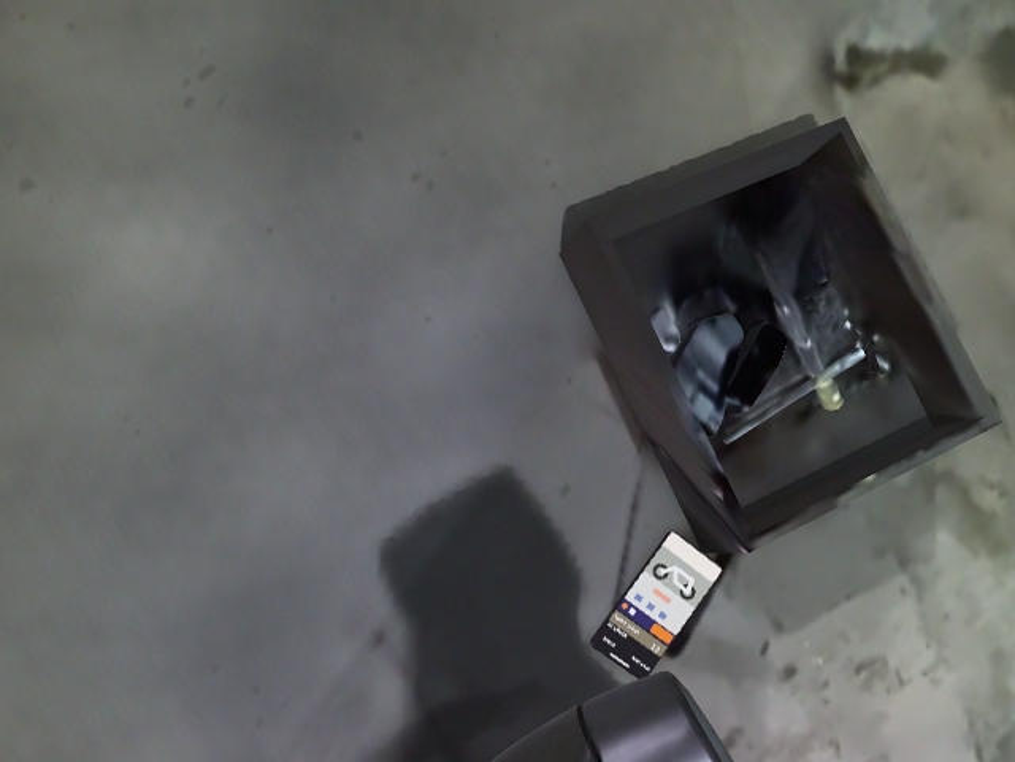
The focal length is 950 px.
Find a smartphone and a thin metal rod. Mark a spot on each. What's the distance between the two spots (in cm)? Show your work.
Smartphone: pixel (639, 634), depth ~ 91.4 cm
Thin metal rod: pixel (819, 380), depth ~ 95.5 cm
Difference across the image ~ 30.6 cm
Depth difference = 95.5 - 91.4 = 4.1 cm
Distance = sqrt(difference across the image**2 + depth difference**2) = sqrt(30.6**2 + 4.1**2) = 30.9 cm
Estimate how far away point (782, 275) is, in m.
0.99
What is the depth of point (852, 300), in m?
1.00
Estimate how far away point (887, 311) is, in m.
0.99
